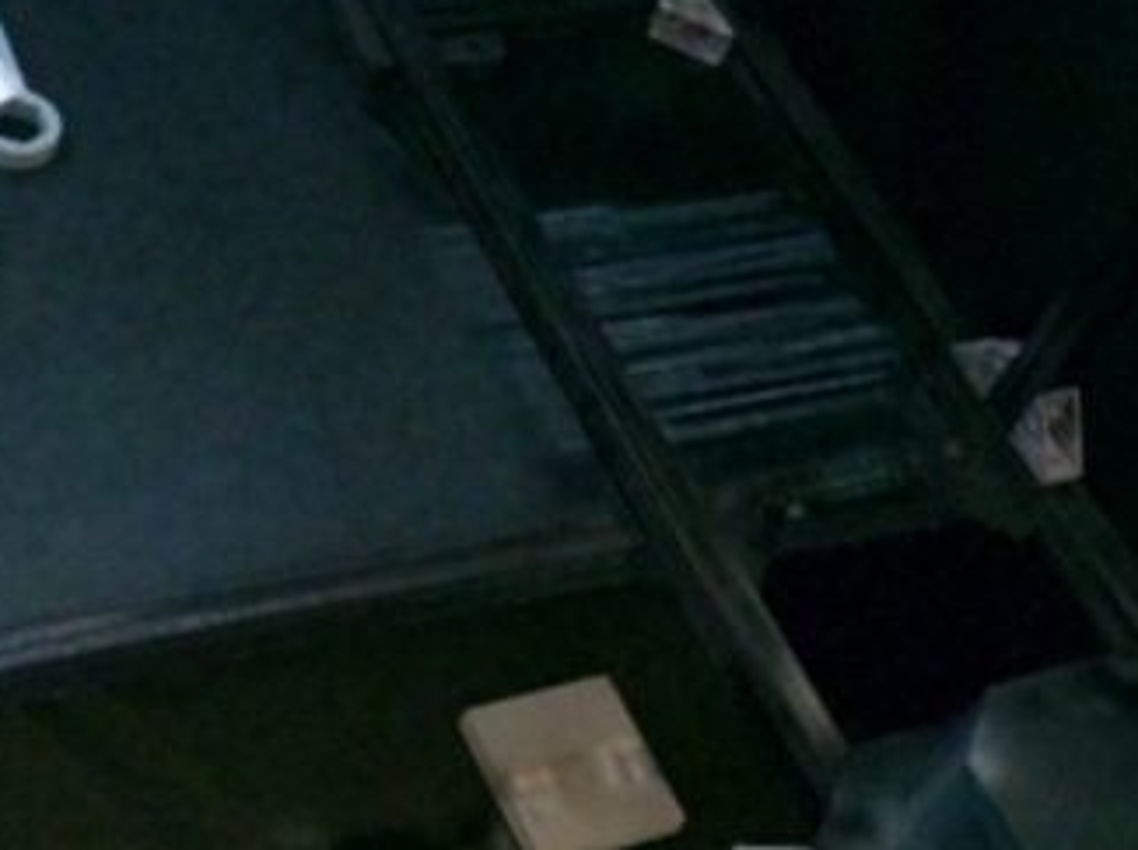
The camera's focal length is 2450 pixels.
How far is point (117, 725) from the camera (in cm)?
105.3
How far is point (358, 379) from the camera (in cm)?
96.7
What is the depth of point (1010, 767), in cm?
81.0
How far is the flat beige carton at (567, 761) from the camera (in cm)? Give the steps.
True span: about 8.0 cm
Edge pixels: (533, 692), (611, 849)
Apparent span = sqrt((611 - 533)^2 + (849 - 692)^2) = 175 px
Depth = focal length * true span / apparent span = 2450 * 8.0 / 175 = 112.0 cm
